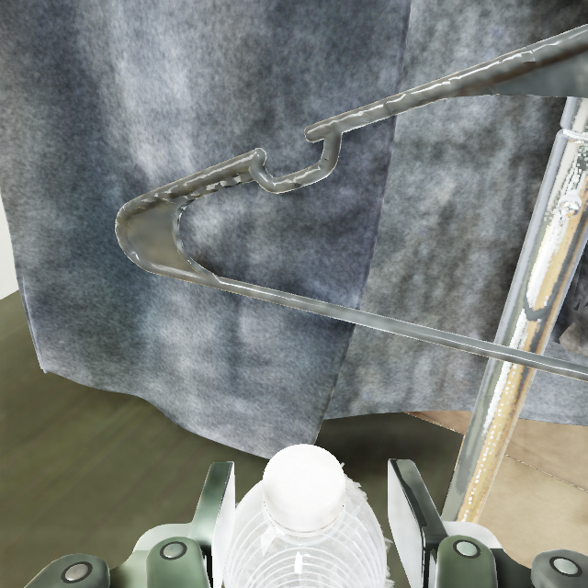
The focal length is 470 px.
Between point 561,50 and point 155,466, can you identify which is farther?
point 155,466

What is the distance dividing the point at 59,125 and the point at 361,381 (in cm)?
28.3

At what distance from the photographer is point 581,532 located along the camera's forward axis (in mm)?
556

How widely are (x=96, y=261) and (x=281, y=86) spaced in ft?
0.647

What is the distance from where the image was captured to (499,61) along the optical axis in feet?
0.498

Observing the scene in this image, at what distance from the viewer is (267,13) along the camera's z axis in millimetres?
188

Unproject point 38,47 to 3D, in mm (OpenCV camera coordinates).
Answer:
(-136, -131, 249)

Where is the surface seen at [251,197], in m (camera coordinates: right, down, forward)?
(-0.022, -0.049, 0.238)

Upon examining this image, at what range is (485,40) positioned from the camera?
0.257 m

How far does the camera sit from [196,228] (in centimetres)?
27.0

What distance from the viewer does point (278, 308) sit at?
0.271m

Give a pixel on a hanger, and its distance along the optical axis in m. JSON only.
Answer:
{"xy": [140, 218], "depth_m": 0.248}

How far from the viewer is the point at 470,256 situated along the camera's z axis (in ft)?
1.070

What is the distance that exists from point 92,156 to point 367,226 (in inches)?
6.97

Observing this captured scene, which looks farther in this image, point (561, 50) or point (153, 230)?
point (153, 230)

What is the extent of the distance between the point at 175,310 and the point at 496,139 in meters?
0.234

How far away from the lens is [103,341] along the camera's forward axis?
0.375m

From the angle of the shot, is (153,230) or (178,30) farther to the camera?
(153,230)
